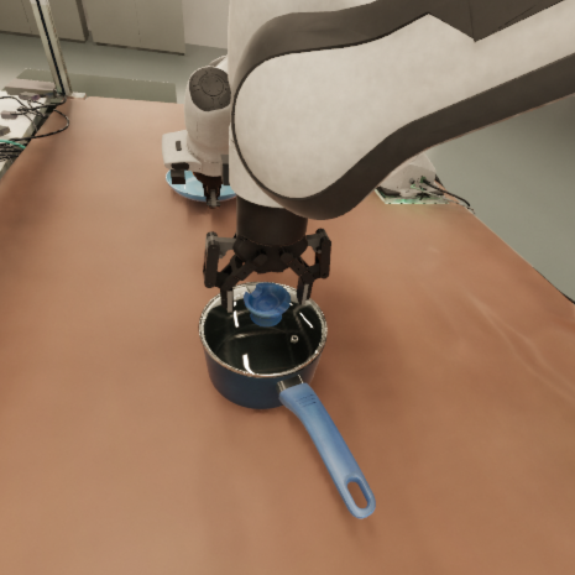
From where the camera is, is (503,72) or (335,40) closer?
(503,72)

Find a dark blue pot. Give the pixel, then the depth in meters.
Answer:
(239, 387), 0.453 meters

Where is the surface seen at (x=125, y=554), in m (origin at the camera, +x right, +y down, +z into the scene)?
(-0.157, 0.265, 0.366)

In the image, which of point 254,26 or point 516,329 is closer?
point 254,26

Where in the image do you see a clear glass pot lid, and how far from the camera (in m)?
(294, 336), 0.463 m

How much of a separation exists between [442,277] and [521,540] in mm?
502

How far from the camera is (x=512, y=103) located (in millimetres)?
131

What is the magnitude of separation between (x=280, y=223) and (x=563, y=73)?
248 millimetres

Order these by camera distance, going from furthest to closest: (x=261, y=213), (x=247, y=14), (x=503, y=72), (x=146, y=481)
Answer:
(x=146, y=481)
(x=261, y=213)
(x=247, y=14)
(x=503, y=72)

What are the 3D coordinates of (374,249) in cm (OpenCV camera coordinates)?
(21.1, -9.0, 82.3)

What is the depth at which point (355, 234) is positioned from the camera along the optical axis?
34.05 inches

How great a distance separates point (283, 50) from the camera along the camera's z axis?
16.2 centimetres

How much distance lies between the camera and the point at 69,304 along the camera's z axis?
611 mm

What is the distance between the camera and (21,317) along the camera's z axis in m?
0.584

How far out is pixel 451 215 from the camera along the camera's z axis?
99.9 cm

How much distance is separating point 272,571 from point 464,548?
21.6 cm

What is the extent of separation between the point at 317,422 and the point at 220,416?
6.42 inches

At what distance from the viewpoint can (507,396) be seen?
1.766 ft

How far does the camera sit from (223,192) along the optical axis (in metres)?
0.940
